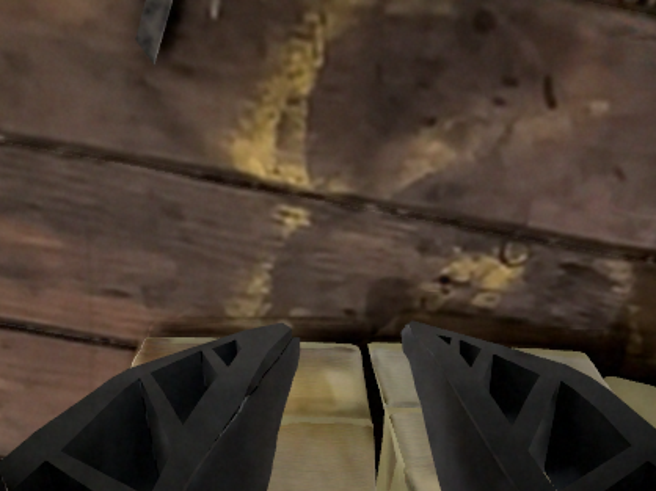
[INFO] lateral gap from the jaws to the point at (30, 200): left by 14.6 cm
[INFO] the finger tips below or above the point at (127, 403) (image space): above
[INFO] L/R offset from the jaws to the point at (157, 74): left by 7.8 cm
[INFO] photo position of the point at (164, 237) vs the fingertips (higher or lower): higher
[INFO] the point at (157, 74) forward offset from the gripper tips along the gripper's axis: 11.8 cm
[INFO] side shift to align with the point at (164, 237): left by 8.7 cm
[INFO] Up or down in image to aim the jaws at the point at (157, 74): up
